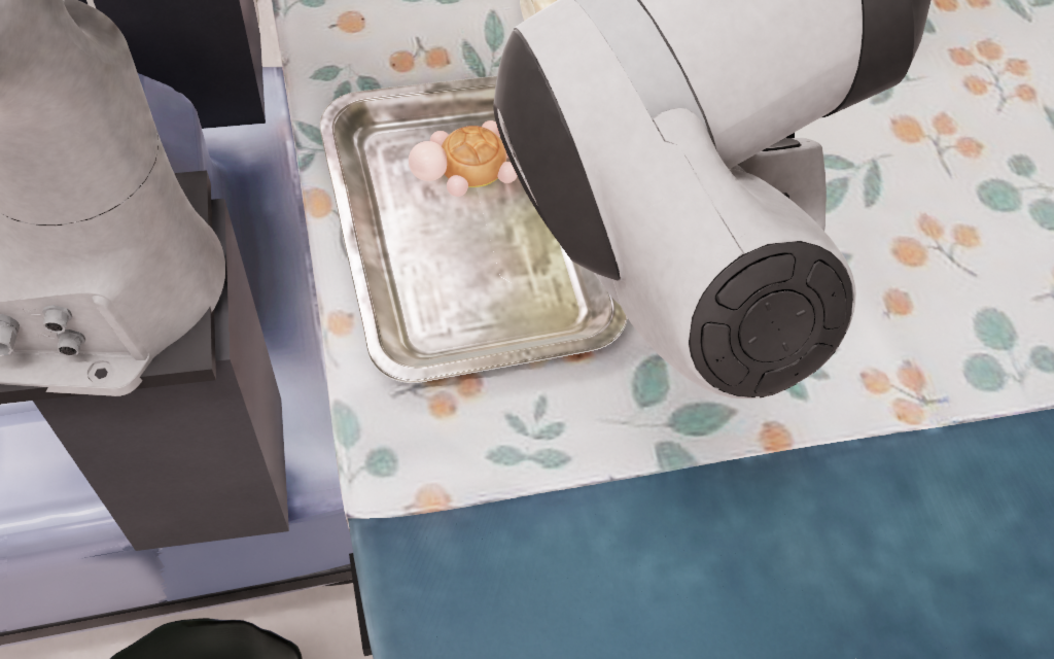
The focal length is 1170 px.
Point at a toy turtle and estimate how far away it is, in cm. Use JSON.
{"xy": [461, 150], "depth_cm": 87.2}
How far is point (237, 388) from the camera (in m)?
0.845
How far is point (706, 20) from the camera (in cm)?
43.9
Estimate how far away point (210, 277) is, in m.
0.808
